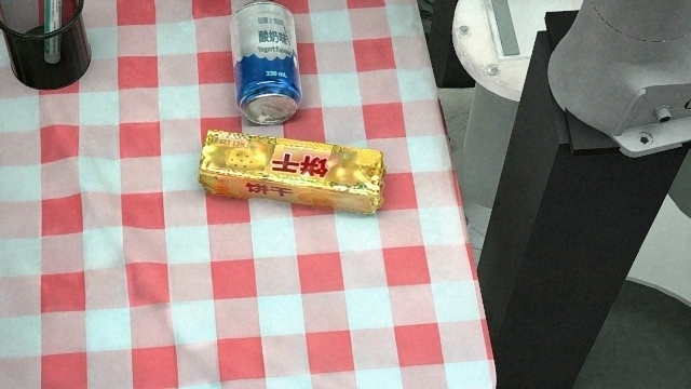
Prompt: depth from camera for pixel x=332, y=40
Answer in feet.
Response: About 4.4 feet.

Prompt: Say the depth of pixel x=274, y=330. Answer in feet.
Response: About 3.9 feet.

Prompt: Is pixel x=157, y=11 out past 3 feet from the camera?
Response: Yes.

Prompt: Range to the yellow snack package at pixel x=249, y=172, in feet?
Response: About 4.0 feet.

